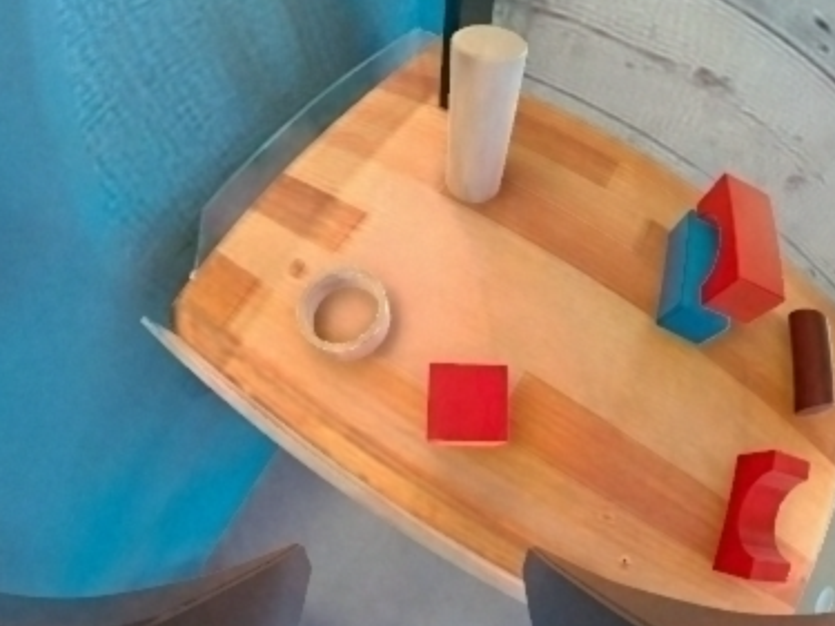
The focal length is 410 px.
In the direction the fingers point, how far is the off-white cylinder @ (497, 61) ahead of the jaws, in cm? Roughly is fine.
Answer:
9 centimetres
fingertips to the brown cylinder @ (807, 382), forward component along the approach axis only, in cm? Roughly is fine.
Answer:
7 centimetres
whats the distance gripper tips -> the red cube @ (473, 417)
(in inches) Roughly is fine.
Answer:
2 inches
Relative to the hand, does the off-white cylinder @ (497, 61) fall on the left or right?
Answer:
right
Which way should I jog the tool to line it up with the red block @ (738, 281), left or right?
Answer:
right
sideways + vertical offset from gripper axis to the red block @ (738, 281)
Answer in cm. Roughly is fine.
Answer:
13 centimetres right; 6 centimetres up
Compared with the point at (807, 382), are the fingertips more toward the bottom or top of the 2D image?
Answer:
bottom
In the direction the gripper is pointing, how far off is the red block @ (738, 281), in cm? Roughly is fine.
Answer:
7 centimetres
